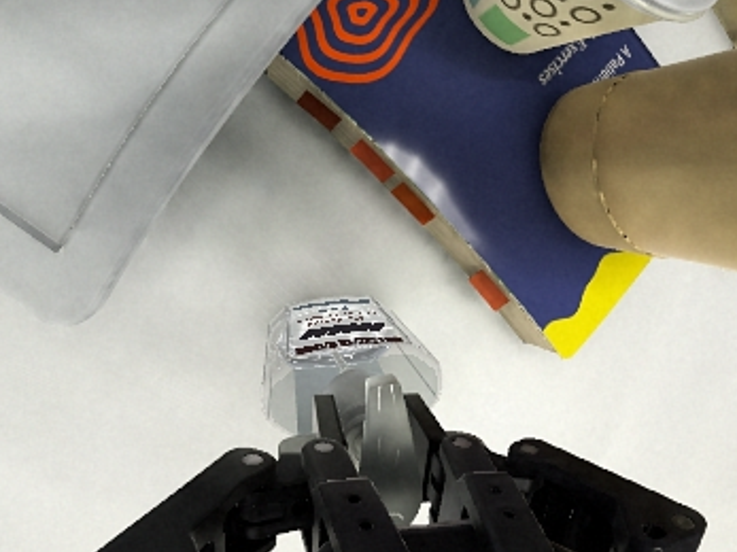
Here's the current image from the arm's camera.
The spot at pixel <224, 92> is how far from the camera?
Answer: 150 millimeters
The spot at pixel <47, 485> is how far from the camera?
Answer: 273 millimeters
The spot at pixel <650, 58> is how far from the camera?
Answer: 260 millimeters
The spot at pixel <355, 255> is how far from the camera?
Answer: 289 millimeters
The spot at pixel <723, 164> is how far from the camera?
Answer: 134 millimeters
